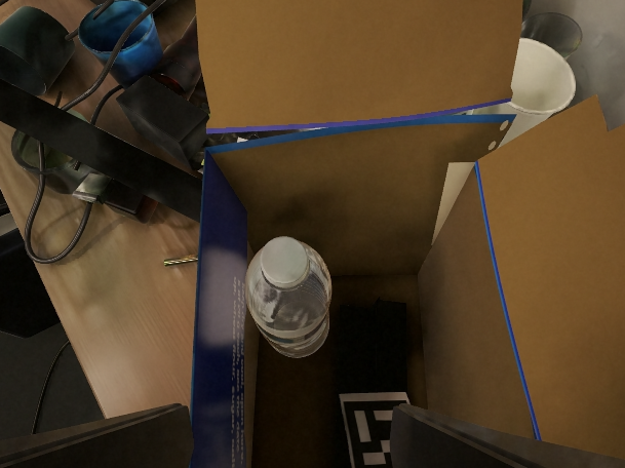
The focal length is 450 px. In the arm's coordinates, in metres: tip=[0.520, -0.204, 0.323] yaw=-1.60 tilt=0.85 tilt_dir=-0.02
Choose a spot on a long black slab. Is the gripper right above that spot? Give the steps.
Long black slab: pixel (109, 149)
Going straight down, the gripper lands at: (312, 418)
Error right in the picture ≈ -0.200 m
Error up in the picture ≈ 0.244 m
Picture right, in the arm's axes = (cos(yaw), sin(yaw)) = (cos(-1.60), sin(-1.60)) = (-0.029, -1.000)
Picture up, in the arm's axes = (-sin(yaw), cos(yaw)) = (1.000, -0.029)
Move = error right · picture right + error up · picture up = -0.200 · (-0.029, -1.000) + 0.244 · (1.000, -0.029) = (0.250, 0.193) m
Goal = tip + move = (0.520, -0.204) + (0.250, 0.193) = (0.770, -0.011) m
Distance to move = √(0.250² + 0.193²) = 0.316 m
Lined up (within 0.02 m)? 0.316 ≥ 0.02, so no
